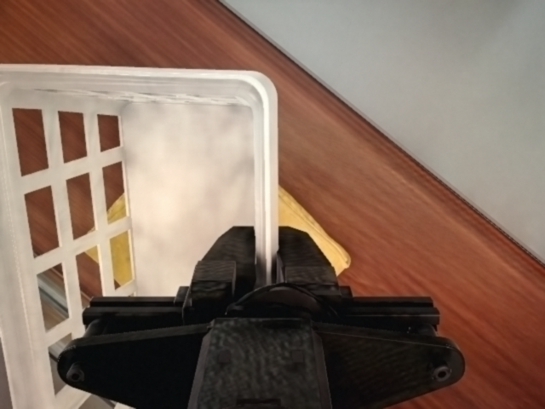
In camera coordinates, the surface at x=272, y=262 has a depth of 166 millimetres.
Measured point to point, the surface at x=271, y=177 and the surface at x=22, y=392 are 137 millimetres apart.
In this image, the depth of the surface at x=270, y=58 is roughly 246 millimetres.
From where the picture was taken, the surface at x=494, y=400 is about 268 millimetres away.
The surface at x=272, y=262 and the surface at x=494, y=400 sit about 168 millimetres from each other.
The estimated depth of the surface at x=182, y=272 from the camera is 248 millimetres.
